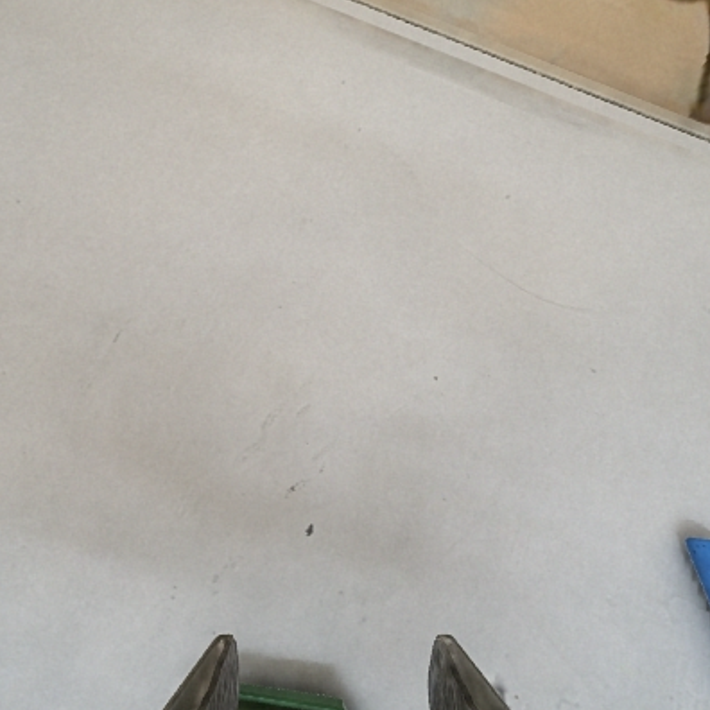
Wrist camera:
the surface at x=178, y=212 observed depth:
21.3cm
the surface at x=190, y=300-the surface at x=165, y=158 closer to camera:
the surface at x=190, y=300
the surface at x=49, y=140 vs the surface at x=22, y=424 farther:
the surface at x=49, y=140
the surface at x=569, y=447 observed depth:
19.1cm
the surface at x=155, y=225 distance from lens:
20.8cm
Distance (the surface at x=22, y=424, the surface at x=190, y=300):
8.1cm
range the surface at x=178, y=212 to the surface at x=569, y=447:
20.4cm
